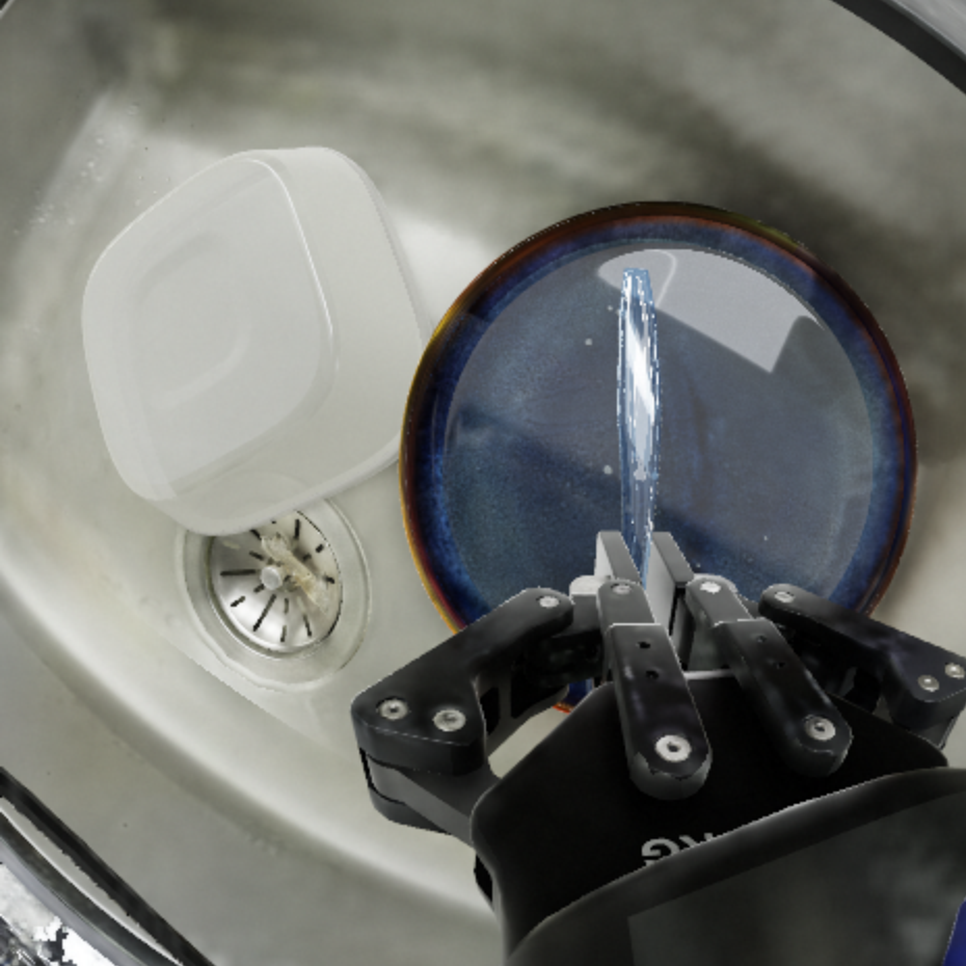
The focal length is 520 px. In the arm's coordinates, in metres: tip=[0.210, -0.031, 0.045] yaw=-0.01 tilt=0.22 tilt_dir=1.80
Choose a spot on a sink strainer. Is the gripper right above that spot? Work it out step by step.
Sink strainer: at (283, 595)
Going straight down, the gripper lands at: (617, 539)
Offset right in the image ≈ -0.173 m
Offset up in the image ≈ -0.049 m
Image right, in the arm's axes = (cos(yaw), sin(yaw)) = (cos(-0.01), sin(-0.01)) = (1.000, -0.010)
Image up, in the arm's axes = (-sin(yaw), cos(yaw)) = (0.010, 1.000)
Move = offset right * image right + offset up * image up = -0.173 * (1.000, -0.010) + (-0.049) * (0.010, 1.000) = (-0.173, -0.047) m
Target = tip + move = (0.210, -0.031) + (-0.173, -0.047) = (0.037, -0.078) m
Distance to move = sqrt((-0.173)^2 + (-0.047)^2) = 0.179 m
Lined up (within 0.02 m)? 0.179 >= 0.02, so no
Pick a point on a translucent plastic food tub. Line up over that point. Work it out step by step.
Translucent plastic food tub: at (258, 281)
Going straight down, the gripper lands at: (617, 539)
Offset right in the image ≈ -0.138 m
Offset up in the image ≈ 0.098 m
Image right, in the arm's axes = (cos(yaw), sin(yaw)) = (cos(-0.01), sin(-0.01)) = (1.000, -0.010)
Image up, in the arm's axes = (-sin(yaw), cos(yaw)) = (0.010, 1.000)
Move = offset right * image right + offset up * image up = -0.138 * (1.000, -0.010) + 0.098 * (0.010, 1.000) = (-0.137, 0.099) m
Target = tip + move = (0.210, -0.031) + (-0.137, 0.099) = (0.073, 0.068) m
Distance to move = sqrt((-0.137)^2 + 0.099^2) = 0.169 m
Already lined up (within 0.02 m)? 0.169 >= 0.02, so no
